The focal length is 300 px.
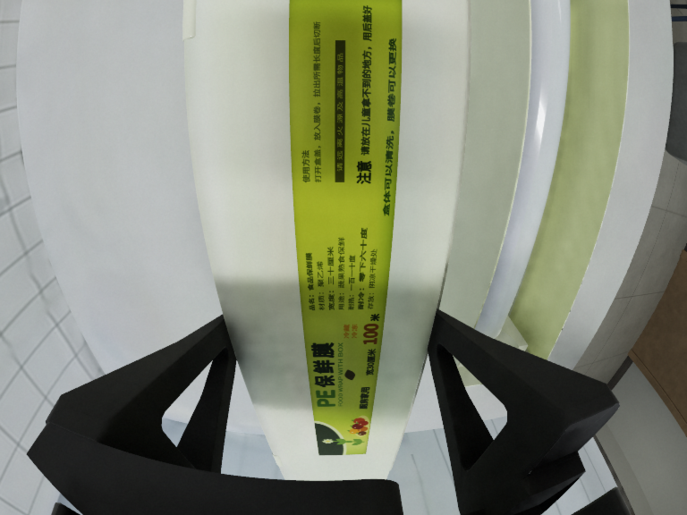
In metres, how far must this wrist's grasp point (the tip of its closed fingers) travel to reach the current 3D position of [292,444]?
0.09

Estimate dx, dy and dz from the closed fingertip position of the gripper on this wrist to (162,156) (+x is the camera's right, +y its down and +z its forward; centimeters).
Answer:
(-11.4, -9.2, 4.8)

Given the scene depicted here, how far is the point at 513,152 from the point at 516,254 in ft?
0.24

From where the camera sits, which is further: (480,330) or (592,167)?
(480,330)

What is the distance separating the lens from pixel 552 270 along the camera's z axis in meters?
0.18

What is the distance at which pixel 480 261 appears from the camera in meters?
0.15

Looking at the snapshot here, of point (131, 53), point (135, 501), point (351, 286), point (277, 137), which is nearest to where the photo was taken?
point (135, 501)

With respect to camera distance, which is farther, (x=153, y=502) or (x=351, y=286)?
(x=351, y=286)

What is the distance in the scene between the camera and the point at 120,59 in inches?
5.02

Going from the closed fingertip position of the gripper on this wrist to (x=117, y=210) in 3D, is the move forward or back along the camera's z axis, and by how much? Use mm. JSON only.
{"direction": "forward", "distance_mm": 62}

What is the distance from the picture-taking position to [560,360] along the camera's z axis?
0.29 meters

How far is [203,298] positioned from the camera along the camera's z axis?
219 mm

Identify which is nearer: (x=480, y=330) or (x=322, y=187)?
(x=322, y=187)

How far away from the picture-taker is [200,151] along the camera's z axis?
0.237 ft

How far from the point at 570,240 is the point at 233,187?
199 millimetres

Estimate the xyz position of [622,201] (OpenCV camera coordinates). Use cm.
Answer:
(26.1, -5.2, 19.3)

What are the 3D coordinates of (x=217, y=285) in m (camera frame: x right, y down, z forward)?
(-0.041, 0.009, 0.093)

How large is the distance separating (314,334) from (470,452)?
6.9 centimetres

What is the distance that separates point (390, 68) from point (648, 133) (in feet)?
0.97

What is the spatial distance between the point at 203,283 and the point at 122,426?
0.18 m

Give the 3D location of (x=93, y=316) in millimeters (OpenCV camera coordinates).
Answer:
(-253, 60, 226)

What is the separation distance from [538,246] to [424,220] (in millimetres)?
173

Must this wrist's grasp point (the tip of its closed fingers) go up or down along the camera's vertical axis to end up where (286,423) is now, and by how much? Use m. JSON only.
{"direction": "down", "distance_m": 0.056}

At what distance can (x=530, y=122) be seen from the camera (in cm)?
12.9

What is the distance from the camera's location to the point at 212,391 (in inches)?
3.63

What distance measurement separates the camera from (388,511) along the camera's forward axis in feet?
0.10

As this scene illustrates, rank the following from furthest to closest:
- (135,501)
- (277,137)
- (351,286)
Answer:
(351,286)
(277,137)
(135,501)
